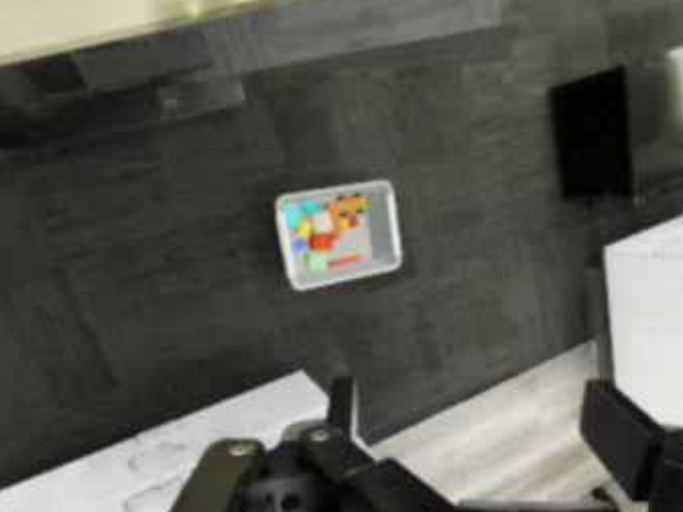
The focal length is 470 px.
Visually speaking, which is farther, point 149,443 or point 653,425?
point 149,443

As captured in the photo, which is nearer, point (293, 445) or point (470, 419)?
point (293, 445)

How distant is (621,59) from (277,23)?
3.949 ft

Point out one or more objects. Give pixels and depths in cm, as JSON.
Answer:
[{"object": "black box", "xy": [641, 122], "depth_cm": 137.0}]

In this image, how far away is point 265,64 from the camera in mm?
1288

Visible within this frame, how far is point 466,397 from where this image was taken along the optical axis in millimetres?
1593

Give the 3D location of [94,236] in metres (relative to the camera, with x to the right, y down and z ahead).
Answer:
(-0.588, -0.031, 1.181)

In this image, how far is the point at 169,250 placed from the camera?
4.061 feet

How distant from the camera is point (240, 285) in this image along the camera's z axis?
1.303 metres

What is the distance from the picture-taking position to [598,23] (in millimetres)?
1637

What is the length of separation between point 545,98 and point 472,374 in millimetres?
959

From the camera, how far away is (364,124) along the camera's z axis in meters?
1.389

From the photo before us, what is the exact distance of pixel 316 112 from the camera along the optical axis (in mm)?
1340

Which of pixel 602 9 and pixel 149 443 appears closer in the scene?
pixel 149 443

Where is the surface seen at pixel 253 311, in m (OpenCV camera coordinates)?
(-0.245, 0.170, 1.318)

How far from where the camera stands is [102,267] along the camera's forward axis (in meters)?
1.190

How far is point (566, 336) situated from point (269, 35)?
1.426m

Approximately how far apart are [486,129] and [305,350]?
899 mm
